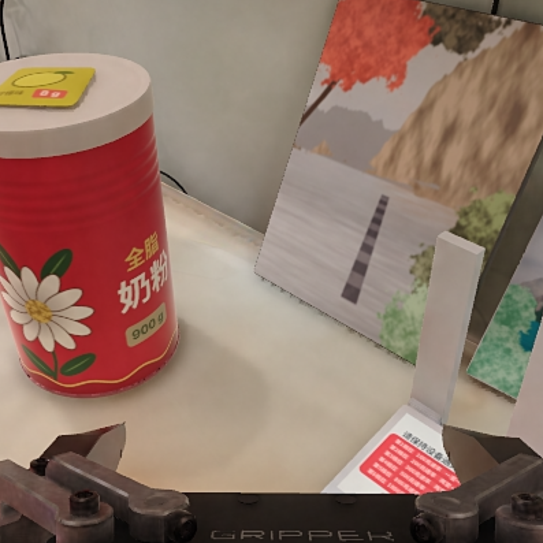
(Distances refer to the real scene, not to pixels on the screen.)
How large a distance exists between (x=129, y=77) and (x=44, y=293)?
151mm

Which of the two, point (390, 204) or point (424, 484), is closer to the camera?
point (424, 484)

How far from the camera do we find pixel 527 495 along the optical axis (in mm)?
118

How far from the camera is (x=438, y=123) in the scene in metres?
0.501

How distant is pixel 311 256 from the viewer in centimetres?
57.5

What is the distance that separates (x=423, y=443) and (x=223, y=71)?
17.32 inches

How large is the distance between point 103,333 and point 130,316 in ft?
0.072

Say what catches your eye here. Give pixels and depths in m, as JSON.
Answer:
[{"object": "large landscape picture board", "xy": [398, 114], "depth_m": 0.520}, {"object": "yellow packet", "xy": [21, 89], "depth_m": 0.407}, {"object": "red milk tin", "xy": [119, 318], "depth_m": 0.460}]

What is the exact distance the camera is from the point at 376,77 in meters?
0.531

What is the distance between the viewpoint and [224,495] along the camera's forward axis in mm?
138

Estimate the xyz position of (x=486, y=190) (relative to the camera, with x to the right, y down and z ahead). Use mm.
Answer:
(149, -56, 480)

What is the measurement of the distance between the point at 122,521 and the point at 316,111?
482 mm

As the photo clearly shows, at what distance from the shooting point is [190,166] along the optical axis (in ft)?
2.652

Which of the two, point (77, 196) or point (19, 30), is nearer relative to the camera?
point (77, 196)

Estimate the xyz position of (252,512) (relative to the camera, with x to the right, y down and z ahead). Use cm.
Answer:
(-0.4, 4.8, 13.0)

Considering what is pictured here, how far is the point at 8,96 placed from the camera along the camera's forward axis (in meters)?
0.401

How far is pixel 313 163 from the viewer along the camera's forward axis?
57.1 centimetres

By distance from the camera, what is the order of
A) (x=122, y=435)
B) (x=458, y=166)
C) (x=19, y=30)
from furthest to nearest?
1. (x=19, y=30)
2. (x=458, y=166)
3. (x=122, y=435)
